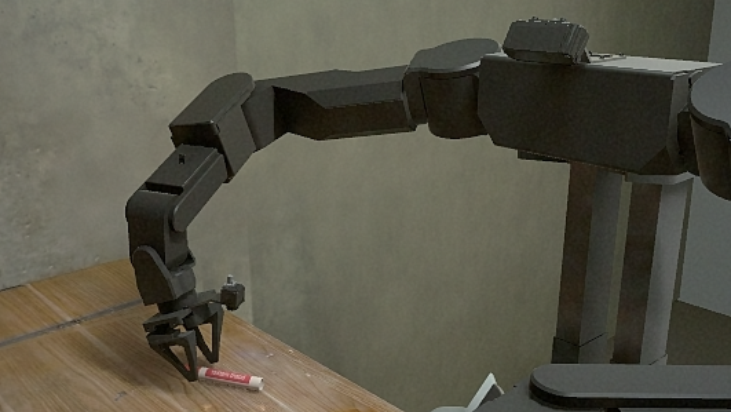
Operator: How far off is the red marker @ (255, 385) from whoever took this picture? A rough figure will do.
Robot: The depth is 41 in.
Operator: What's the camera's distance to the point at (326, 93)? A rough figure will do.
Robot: The point at (326, 93) sits about 44 in away.
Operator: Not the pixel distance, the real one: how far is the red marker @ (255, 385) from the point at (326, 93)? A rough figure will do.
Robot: About 17 in, straight-line.
